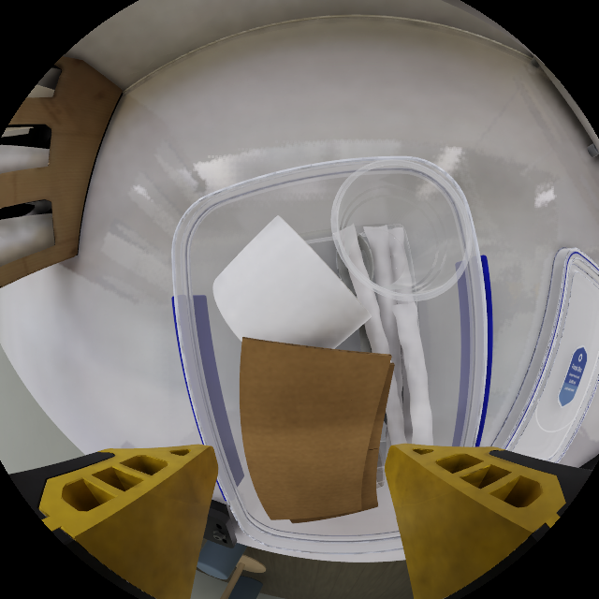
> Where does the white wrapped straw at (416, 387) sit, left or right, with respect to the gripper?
right
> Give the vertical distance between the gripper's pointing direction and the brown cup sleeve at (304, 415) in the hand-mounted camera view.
1 cm up
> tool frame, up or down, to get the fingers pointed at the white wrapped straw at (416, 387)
up
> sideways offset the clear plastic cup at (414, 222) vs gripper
5 cm right
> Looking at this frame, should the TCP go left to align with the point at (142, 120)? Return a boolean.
true
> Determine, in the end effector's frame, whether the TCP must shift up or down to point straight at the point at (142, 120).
up
